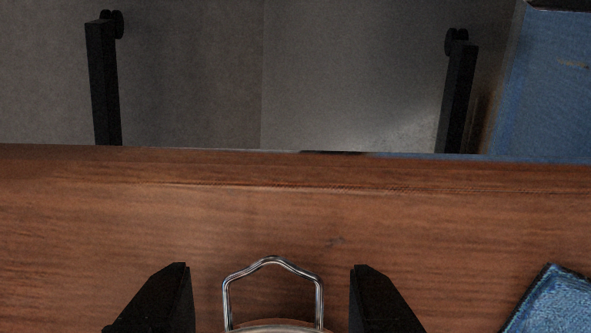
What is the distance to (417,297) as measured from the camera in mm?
215

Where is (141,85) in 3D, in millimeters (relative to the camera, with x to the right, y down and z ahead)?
(-232, -122, 798)

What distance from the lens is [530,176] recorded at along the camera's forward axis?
200 millimetres

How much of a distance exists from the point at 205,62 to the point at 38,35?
24.5 centimetres

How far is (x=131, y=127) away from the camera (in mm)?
823

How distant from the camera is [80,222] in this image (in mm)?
203

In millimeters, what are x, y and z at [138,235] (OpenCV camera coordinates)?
(-60, 27, 205)

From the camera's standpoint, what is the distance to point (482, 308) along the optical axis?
0.217m

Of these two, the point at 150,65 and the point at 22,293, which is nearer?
the point at 22,293

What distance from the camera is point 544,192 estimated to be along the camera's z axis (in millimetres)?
198

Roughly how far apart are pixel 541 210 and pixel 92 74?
0.629 meters

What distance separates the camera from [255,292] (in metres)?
0.214

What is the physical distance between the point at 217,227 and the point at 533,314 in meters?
0.128

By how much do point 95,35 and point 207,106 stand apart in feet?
0.635

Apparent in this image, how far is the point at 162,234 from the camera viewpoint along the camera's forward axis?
205 mm

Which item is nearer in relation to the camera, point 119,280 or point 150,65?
point 119,280
